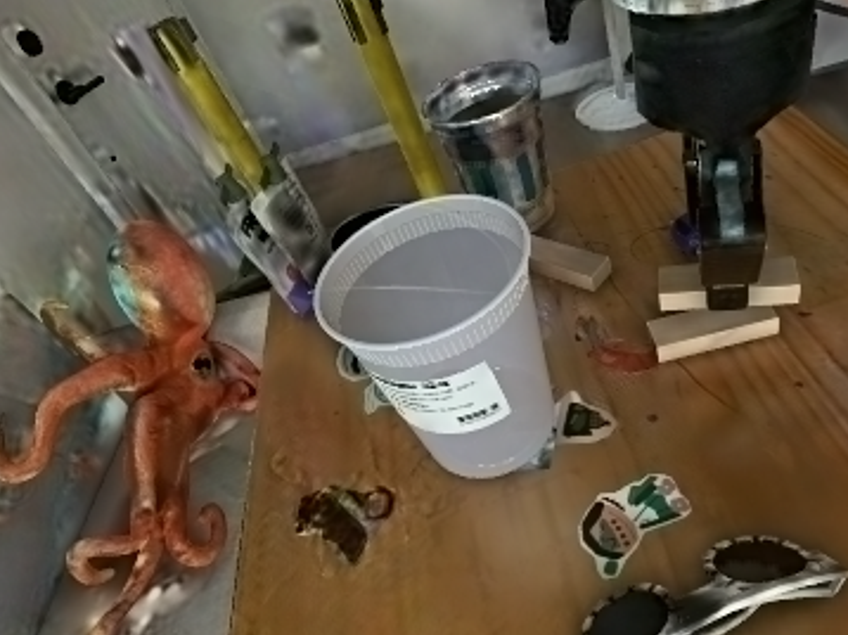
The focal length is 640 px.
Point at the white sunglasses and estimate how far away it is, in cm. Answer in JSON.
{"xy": [782, 565], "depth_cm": 29.0}
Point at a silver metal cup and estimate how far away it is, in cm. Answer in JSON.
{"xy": [474, 129], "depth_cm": 46.9}
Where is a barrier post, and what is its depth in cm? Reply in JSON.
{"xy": [389, 86], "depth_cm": 130.8}
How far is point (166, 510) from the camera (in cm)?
99.3
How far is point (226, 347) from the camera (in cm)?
129.6
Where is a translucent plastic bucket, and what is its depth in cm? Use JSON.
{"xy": [432, 278], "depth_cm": 40.1}
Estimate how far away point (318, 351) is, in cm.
52.1
